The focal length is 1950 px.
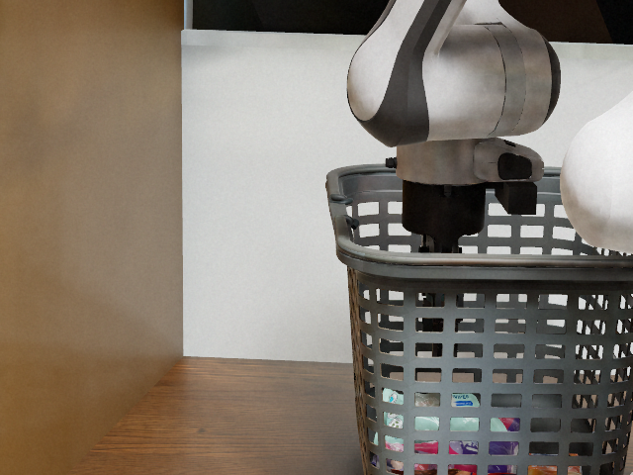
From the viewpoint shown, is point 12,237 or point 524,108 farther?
point 12,237

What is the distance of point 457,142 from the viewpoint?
1.709 metres

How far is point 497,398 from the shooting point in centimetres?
207.7

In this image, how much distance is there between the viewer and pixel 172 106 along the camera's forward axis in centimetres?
224.0

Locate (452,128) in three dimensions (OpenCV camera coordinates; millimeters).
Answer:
(113, -90, 1613)

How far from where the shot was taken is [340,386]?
2230 millimetres

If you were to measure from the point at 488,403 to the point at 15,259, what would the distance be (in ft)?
1.442

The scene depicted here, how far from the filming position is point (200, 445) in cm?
201.4

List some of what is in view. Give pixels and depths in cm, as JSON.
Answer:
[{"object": "grey plastic basket", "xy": [406, 272], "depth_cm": 164.0}]

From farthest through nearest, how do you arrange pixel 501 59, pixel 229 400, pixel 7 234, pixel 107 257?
pixel 229 400, pixel 107 257, pixel 7 234, pixel 501 59

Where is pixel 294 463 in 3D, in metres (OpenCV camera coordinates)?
(-0.022, 0.228, 1.965)

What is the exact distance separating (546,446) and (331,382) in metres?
0.370

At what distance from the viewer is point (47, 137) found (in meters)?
1.815

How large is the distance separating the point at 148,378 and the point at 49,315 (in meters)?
0.365

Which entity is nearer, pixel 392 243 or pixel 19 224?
pixel 19 224

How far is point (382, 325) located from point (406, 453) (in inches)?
14.23

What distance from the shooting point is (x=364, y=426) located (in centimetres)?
177.9

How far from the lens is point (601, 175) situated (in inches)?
55.33
